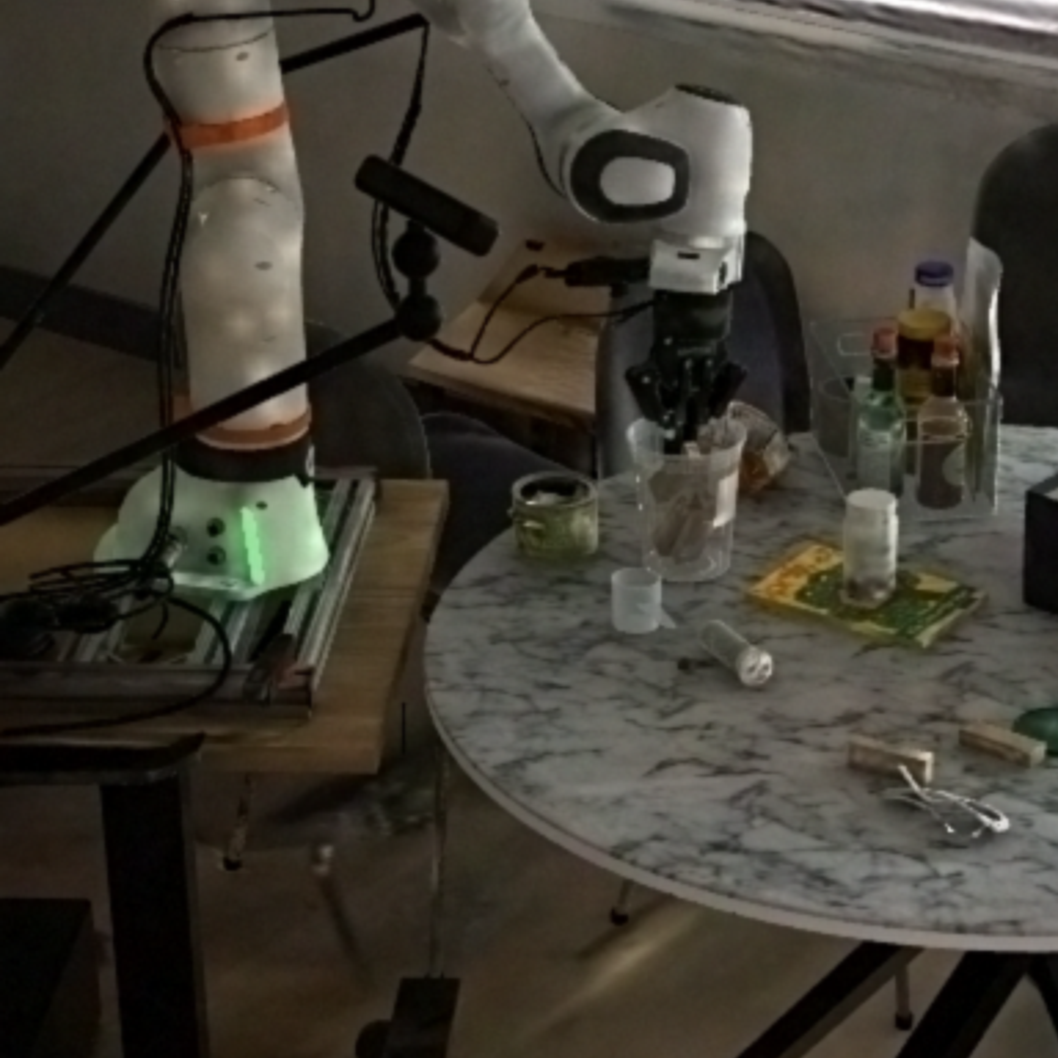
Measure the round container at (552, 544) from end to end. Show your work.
Physical span ~ 8.0 cm
Edge pixels: (515, 516), (597, 516)
Apparent span = 597 - 515 = 82 px
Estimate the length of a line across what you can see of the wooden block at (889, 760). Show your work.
Physical span ~ 7.8 cm
Edge pixels: (846, 750), (930, 770)
Apparent span = sqrt((930 - 846)**2 + (770 - 750)**2) = 86 px
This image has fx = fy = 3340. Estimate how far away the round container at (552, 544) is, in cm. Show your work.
Distance = focal length * physical span / apparent span = 3340 * 8.0 / 82 = 325.9 cm
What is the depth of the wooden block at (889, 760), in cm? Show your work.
Distance = focal length * physical span / apparent span = 3340 * 7.8 / 86 = 302.9 cm
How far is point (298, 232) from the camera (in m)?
3.072
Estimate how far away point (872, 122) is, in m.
4.735
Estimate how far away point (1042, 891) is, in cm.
270.0
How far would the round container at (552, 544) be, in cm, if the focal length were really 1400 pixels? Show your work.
Distance = focal length * physical span / apparent span = 1400 * 8.0 / 82 = 136.6 cm
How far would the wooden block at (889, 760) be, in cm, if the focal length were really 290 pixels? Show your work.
Distance = focal length * physical span / apparent span = 290 * 7.8 / 86 = 26.3 cm
